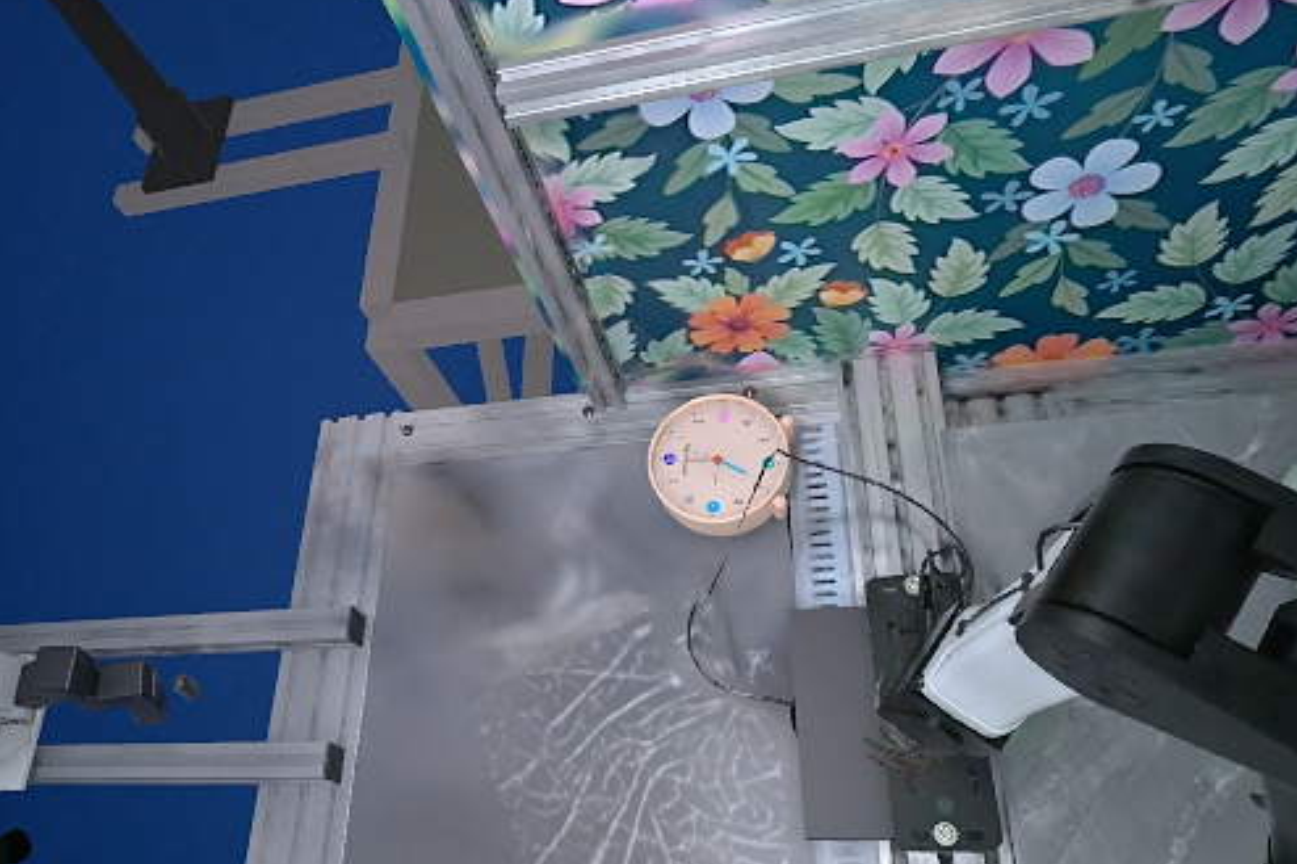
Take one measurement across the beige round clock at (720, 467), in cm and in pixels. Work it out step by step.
Physical size ≈ 12.5 cm
Opposite edges: (720, 394), (720, 535)
Apparent size = 535 - 394 = 141 px
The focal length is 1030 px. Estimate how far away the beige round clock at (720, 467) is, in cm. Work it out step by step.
Distance = focal length × physical size / apparent size = 1030 × 12.5 / 141 = 91.3 cm
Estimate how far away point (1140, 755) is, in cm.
71.5
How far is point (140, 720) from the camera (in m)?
0.855
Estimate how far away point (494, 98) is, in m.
0.647
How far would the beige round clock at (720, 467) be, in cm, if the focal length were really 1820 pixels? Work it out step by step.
Distance = focal length × physical size / apparent size = 1820 × 12.5 / 141 = 161.3 cm
